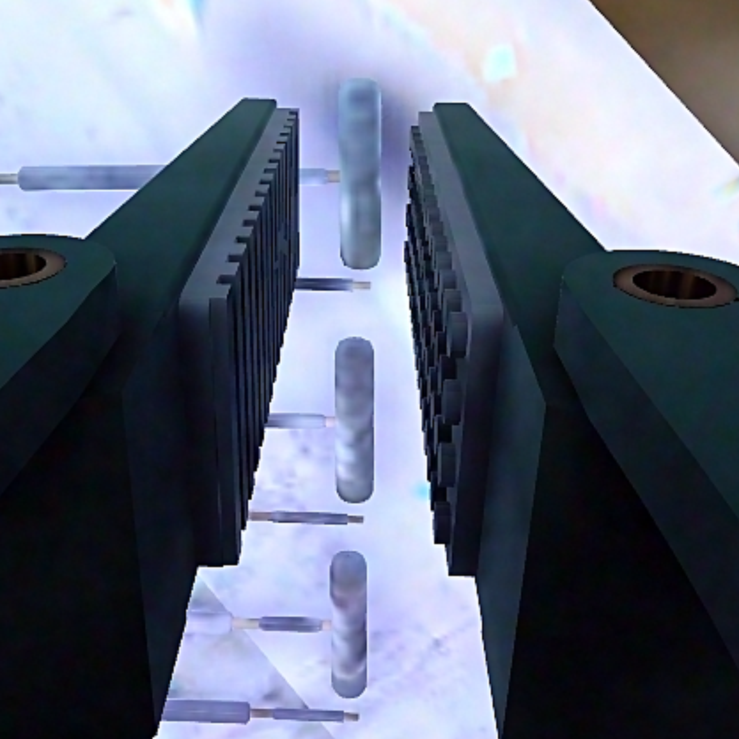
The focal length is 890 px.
Could you check if the rounded rod near column 357, row 135 is closer to the camera than 4 inches?
1: Yes
2: No
Answer: 2
Tell me the distance between the camera and the spot at column 357, row 108.
1: 5.3 inches
2: 10.0 inches
Answer: 1
Is the spot at column 197, row 23 or is the spot at column 302, row 738 the farther one from the camera?
1: the spot at column 302, row 738
2: the spot at column 197, row 23
Answer: 1
What is the depth value of the spot at column 692, row 245?
1: 3.0 inches
2: 5.9 inches
Answer: 2
distance from camera to the spot at column 358, row 637?
1: 3.2 inches
2: 1.5 inches
3: 13.4 inches
4: 6.5 inches
Answer: 4
